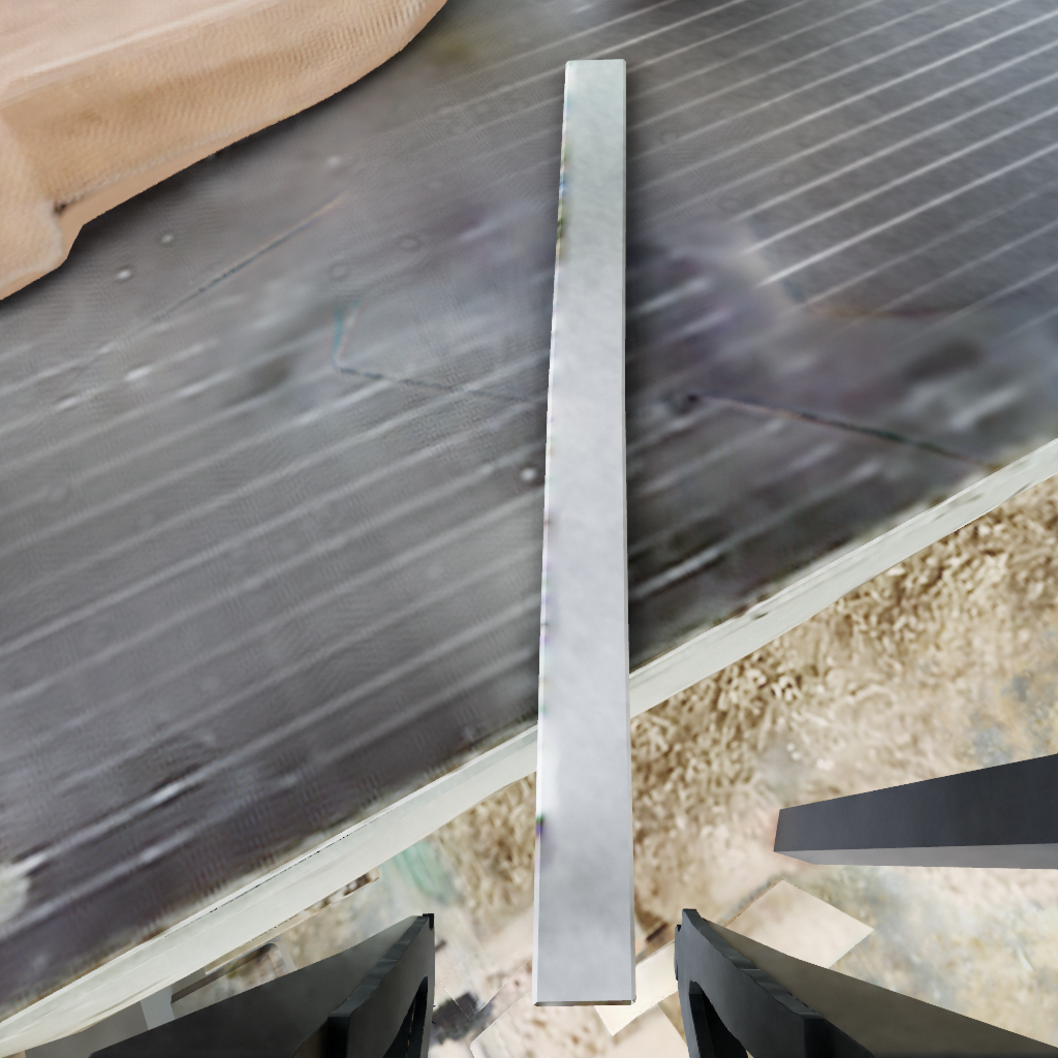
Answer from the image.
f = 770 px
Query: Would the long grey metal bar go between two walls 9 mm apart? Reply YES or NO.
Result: NO
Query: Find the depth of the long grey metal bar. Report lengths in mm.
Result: 190 mm
